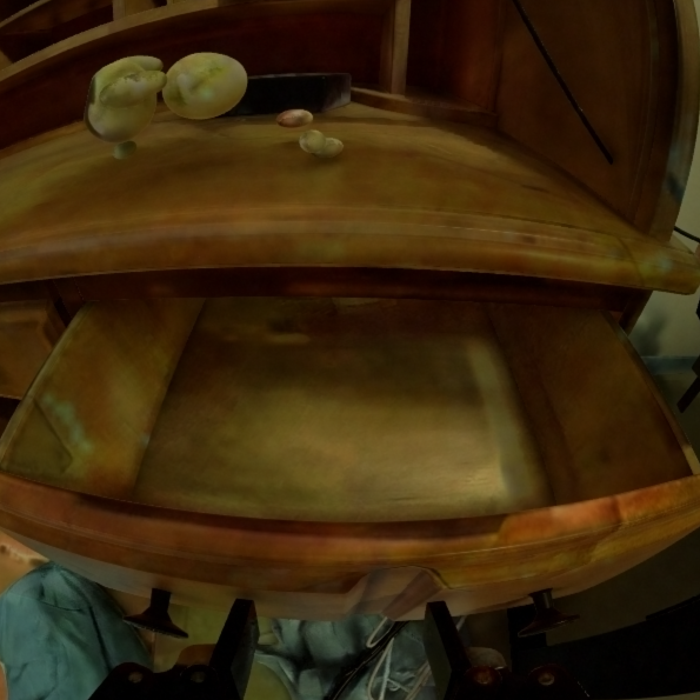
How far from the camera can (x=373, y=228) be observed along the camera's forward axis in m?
0.14

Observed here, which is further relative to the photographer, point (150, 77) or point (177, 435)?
point (177, 435)

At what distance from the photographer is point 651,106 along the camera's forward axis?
13.1 cm

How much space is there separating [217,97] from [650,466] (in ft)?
0.92

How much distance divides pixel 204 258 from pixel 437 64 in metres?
0.59

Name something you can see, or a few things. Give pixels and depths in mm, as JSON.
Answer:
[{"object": "rounded toy", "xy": [195, 85], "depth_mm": 136}]

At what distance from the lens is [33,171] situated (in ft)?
0.89

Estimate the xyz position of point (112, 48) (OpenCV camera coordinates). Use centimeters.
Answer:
(-42.0, -53.5, 42.0)

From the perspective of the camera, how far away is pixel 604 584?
2.094ft

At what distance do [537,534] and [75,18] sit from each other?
89.8 centimetres

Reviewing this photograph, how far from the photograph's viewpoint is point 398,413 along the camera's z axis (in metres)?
0.29

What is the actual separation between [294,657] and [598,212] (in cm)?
77.6

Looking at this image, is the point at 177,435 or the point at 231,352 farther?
the point at 231,352

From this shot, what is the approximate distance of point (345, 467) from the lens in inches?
9.94

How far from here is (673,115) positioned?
0.12 meters

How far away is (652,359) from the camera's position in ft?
3.51

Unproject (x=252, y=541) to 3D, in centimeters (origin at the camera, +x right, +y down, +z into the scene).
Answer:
(-2.8, 5.5, 9.5)

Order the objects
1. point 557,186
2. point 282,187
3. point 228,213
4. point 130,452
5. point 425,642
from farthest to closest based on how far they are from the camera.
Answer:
point 130,452 → point 557,186 → point 282,187 → point 228,213 → point 425,642
